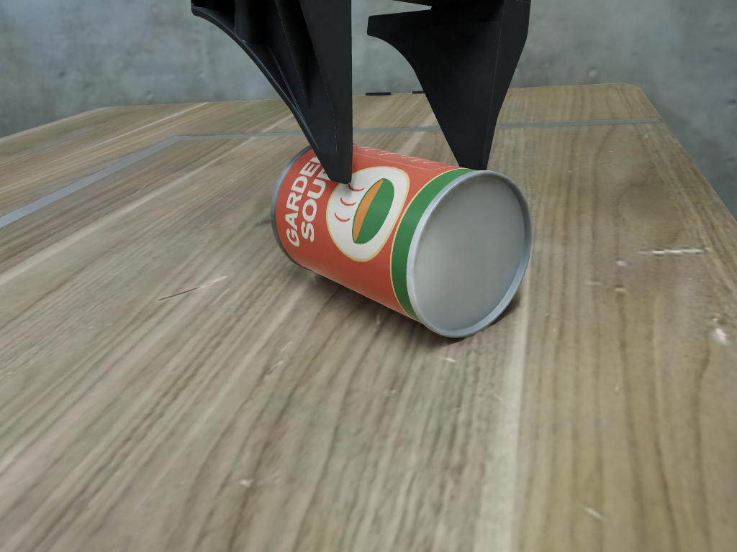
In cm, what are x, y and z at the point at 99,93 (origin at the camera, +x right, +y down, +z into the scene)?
(-39.4, -26.8, 99.2)

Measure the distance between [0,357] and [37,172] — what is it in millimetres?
384

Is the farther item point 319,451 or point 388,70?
point 388,70

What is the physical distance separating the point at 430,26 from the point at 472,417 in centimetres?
20.4

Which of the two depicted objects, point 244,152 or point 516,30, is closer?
point 516,30

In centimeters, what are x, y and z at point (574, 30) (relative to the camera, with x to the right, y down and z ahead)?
(24.5, -29.2, 80.4)

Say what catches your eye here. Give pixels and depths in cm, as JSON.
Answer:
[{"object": "soup can", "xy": [466, 245], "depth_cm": 26.4}]

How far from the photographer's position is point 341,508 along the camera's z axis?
19.1 centimetres

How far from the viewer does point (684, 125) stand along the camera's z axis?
0.815 meters

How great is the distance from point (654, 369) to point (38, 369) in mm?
242

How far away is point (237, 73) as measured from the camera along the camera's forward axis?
0.929m

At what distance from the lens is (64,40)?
973 mm

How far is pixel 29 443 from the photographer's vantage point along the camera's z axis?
232 mm

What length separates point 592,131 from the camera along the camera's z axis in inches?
23.37

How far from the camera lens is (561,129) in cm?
60.9

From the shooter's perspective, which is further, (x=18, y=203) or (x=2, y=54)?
(x=2, y=54)

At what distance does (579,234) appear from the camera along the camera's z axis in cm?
36.9

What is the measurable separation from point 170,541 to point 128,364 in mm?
109
